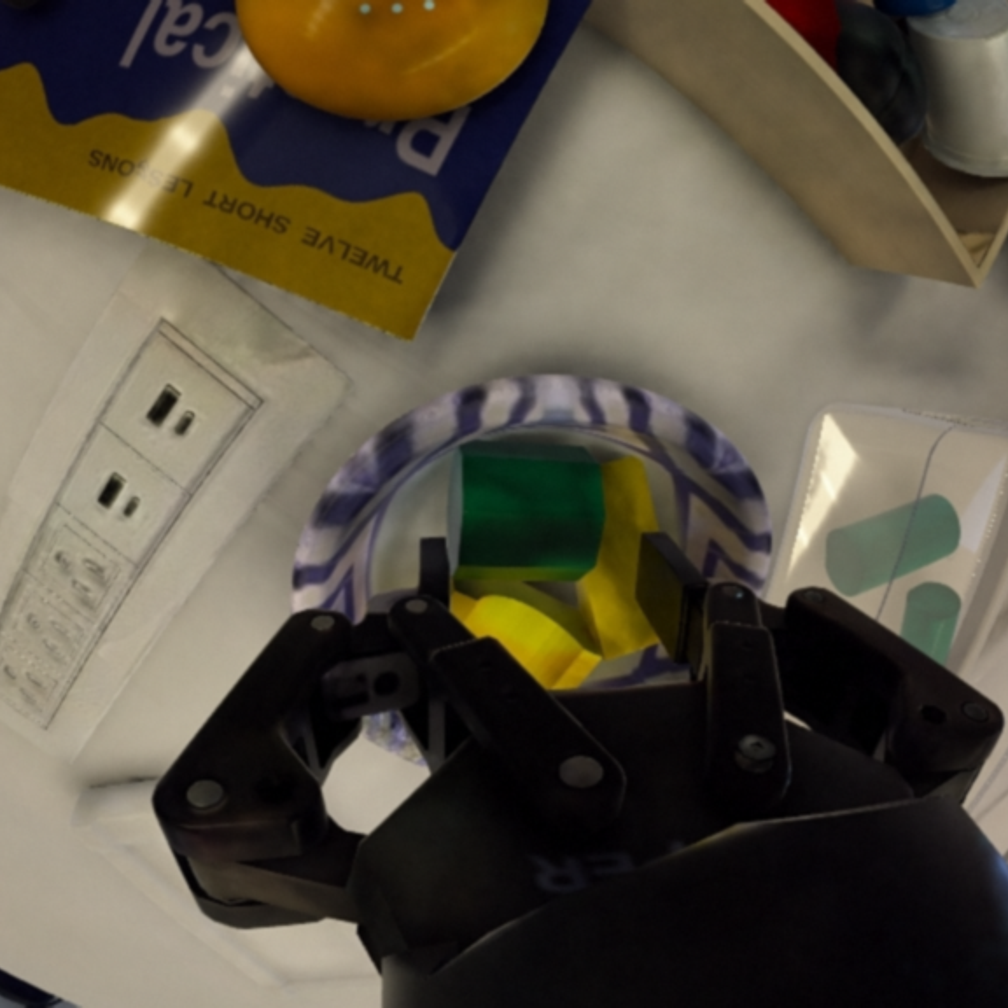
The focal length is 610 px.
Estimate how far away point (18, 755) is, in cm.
23.6
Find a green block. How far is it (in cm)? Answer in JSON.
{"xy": [534, 511], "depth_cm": 16.2}
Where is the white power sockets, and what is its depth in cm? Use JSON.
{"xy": [240, 396], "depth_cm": 17.9}
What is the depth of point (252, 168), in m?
0.12
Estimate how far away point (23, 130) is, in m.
0.10
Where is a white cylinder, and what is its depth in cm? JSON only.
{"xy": [956, 53], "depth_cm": 9.3}
